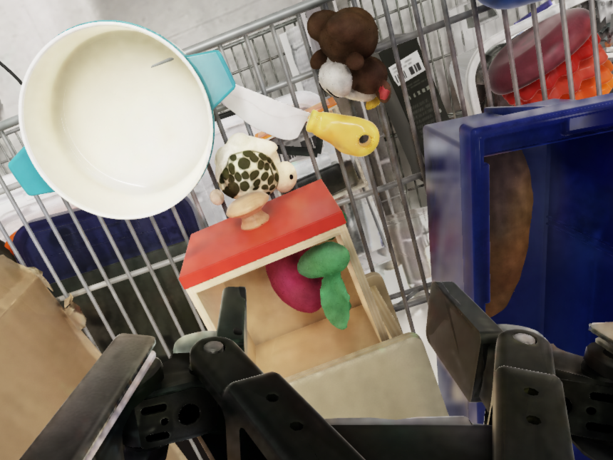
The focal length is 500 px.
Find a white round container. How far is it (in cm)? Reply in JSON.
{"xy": [74, 117], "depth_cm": 37.3}
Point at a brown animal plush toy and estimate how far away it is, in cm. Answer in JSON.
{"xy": [353, 80], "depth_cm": 34.6}
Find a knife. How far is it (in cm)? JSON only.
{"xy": [278, 112], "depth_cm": 37.4}
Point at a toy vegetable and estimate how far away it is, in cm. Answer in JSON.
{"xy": [320, 278], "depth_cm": 36.1}
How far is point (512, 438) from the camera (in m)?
0.083
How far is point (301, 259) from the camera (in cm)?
34.2
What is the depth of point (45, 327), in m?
0.412
